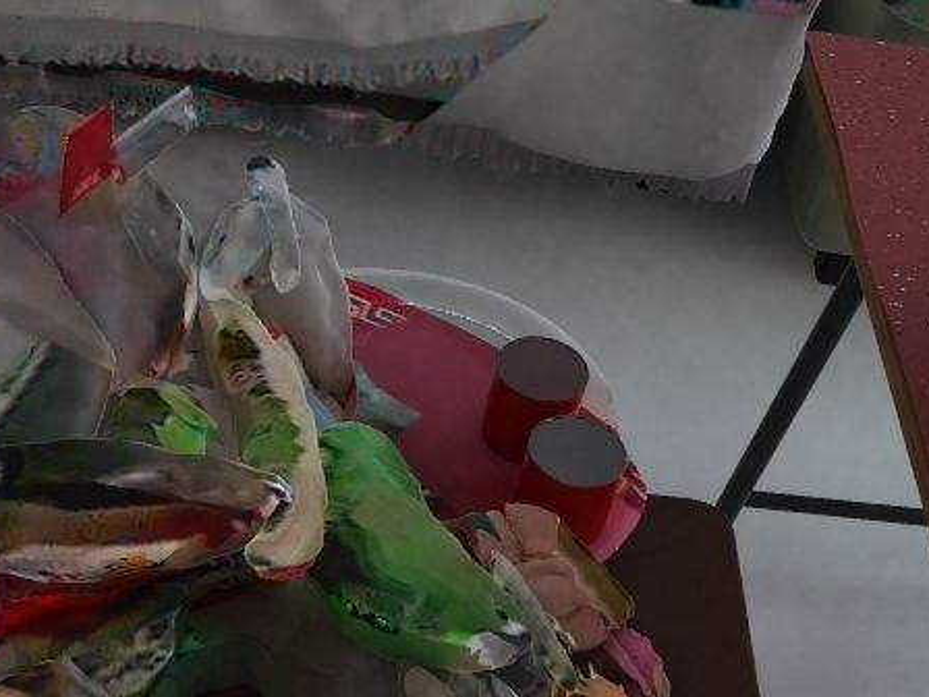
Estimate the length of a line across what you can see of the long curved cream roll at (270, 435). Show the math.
True span ≈ 4.8 cm
Opposite edges: (236, 442), (315, 427)
Span in pixels = √((315 - 236)² + (442 - 427)²) = 80 px
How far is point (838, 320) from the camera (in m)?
1.212
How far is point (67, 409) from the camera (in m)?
0.842
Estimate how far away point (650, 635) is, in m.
0.973
